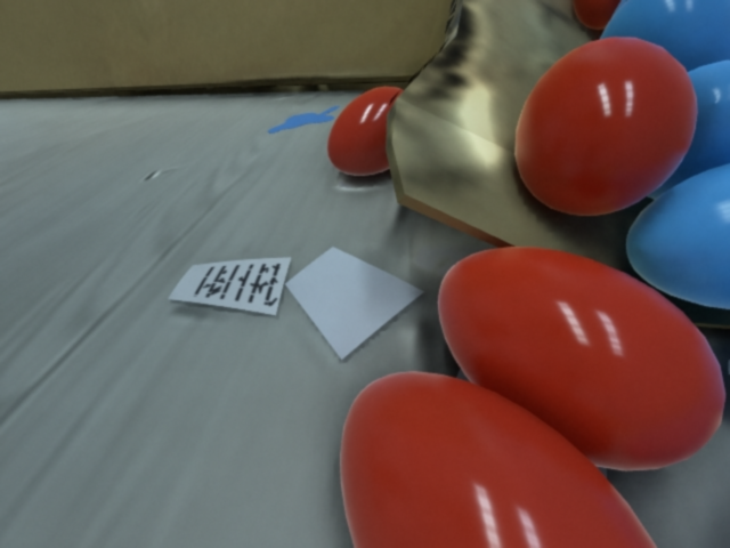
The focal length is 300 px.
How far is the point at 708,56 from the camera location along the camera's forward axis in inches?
2.77

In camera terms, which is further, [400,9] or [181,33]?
[181,33]

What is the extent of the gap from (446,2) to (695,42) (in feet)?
0.465

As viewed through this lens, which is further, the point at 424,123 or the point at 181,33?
the point at 181,33

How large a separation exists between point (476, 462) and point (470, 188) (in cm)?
4.9

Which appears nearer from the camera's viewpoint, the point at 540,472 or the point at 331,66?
the point at 540,472

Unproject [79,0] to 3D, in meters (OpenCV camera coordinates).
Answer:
(-0.226, -0.216, 0.239)

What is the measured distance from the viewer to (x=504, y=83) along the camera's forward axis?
0.084m

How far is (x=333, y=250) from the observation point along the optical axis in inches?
3.58

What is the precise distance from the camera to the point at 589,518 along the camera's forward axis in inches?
1.00

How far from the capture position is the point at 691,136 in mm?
49

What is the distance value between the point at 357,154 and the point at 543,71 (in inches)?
2.48

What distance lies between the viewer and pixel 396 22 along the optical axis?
17.8 centimetres

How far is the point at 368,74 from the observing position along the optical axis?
19.1cm

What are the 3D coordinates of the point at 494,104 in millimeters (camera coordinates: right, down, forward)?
(34, -45, 80)

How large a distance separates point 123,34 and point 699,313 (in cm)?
36.7

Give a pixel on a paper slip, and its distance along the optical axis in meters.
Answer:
[361, 289], 0.079 meters

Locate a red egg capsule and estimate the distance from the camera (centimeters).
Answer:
(605, 338), 3.4 centimeters

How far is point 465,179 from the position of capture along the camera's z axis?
0.063 metres
